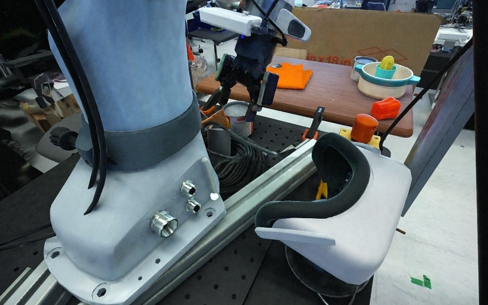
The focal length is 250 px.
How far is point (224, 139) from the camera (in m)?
0.44
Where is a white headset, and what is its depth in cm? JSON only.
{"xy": [359, 245], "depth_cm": 21.7}
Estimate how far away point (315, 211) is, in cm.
23.7
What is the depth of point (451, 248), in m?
1.13
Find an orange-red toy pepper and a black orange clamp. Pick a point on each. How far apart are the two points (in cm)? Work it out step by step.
Orange-red toy pepper: at (382, 108), depth ~ 56.8 cm
Black orange clamp: at (318, 116), depth ~ 53.7 cm
Offset across the image ~ 15.9 cm
Depth offset = 56.8 - 53.7 = 3.1 cm
Total distance = sqrt(offset across the image**2 + depth offset**2) = sqrt(15.9**2 + 3.1**2) = 16.2 cm
